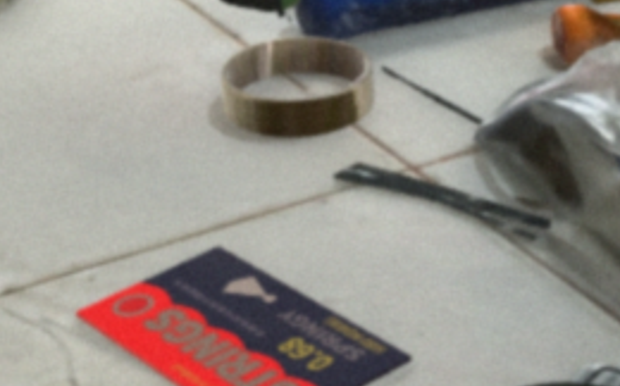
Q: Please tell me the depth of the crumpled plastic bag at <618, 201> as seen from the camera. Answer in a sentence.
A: Measured from the camera, the crumpled plastic bag at <618, 201> is 0.766 m away.
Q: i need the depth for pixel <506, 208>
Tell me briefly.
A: Pixel <506, 208> has a depth from the camera of 0.820 m.
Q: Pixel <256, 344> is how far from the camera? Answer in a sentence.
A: Seen from the camera, pixel <256, 344> lies at a depth of 0.729 m.
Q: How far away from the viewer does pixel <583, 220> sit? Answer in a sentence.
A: From the look of it, pixel <583, 220> is 0.779 m from the camera.
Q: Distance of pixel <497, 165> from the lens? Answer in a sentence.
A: From the viewpoint of this photo, pixel <497, 165> is 0.842 m away.
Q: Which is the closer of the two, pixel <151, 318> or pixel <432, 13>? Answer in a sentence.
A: In this photo, of pixel <151, 318> and pixel <432, 13>, the one closer to the camera is pixel <151, 318>.
